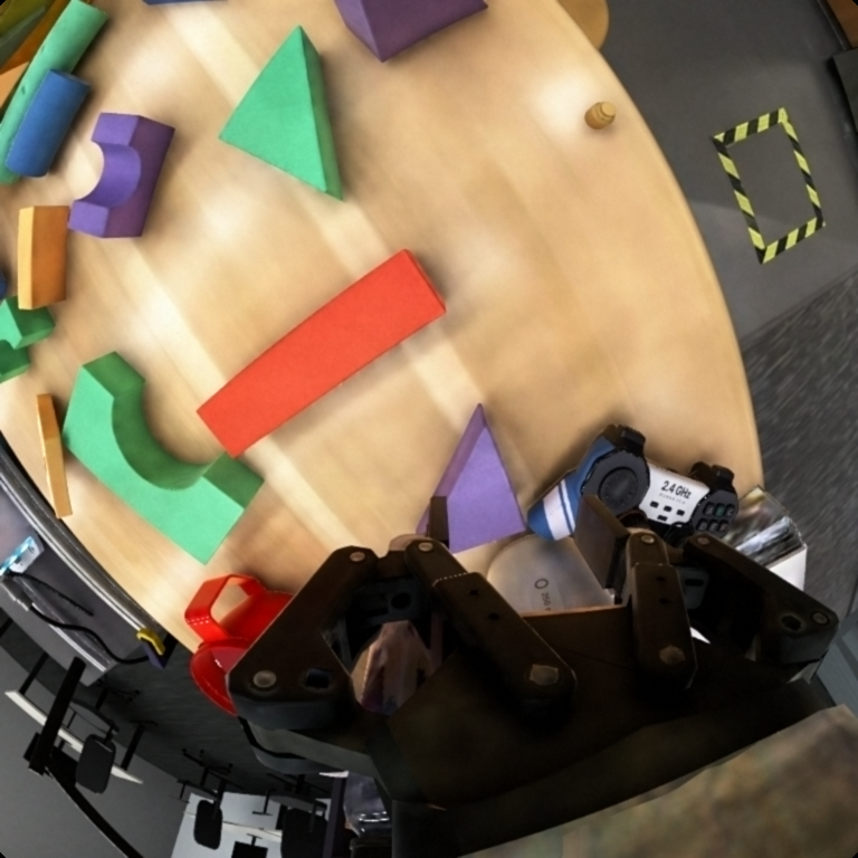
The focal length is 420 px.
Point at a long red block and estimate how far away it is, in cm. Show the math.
Location: (326, 342)
Edges: (299, 325), (339, 384)
Size in pixels = √((339 - 299)² + (384 - 325)²) = 71 px
Real size ≈ 3.6 cm
Distance from the camera = focal length × real size / size in pixels = 420 × 3.6 / 71 = 21.3 cm
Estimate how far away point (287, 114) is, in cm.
15.2
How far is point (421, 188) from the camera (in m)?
0.200
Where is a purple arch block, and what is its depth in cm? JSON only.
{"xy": [123, 211], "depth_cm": 17.7}
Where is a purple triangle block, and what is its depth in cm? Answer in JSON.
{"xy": [493, 495], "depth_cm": 23.1}
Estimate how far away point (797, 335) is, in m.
1.197
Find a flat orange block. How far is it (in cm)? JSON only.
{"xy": [41, 250], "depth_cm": 18.0}
